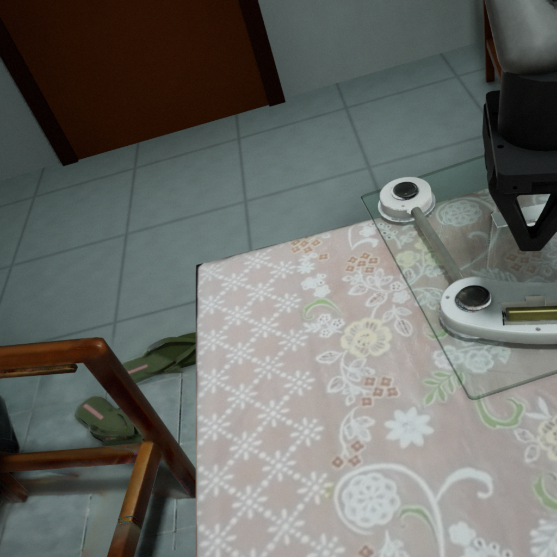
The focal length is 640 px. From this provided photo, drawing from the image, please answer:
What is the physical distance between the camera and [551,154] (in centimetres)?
38.1

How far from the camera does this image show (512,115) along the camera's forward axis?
383mm

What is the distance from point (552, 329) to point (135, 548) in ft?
2.878

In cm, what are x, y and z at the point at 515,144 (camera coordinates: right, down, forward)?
(14.6, -8.2, 39.3)

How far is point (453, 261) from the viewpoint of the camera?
529 millimetres

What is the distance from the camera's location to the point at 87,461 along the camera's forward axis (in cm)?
126.8

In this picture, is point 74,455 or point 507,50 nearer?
point 507,50

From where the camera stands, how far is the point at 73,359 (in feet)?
3.382

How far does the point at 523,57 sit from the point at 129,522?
3.214 feet

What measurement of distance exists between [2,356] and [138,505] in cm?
34.5

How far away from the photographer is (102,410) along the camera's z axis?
61.44 inches

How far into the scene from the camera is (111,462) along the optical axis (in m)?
1.259

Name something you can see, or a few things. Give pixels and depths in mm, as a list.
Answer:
- wooden chair (91,353): 1015 mm
- gold battery (520,316): 473 mm

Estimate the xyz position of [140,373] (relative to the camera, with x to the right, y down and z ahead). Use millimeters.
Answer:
(-350, 242, 1617)

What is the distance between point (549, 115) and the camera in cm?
36.8

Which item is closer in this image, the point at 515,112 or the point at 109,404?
the point at 515,112

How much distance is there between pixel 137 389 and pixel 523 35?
2.979 feet

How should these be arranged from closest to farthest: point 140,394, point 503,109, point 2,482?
point 503,109, point 140,394, point 2,482
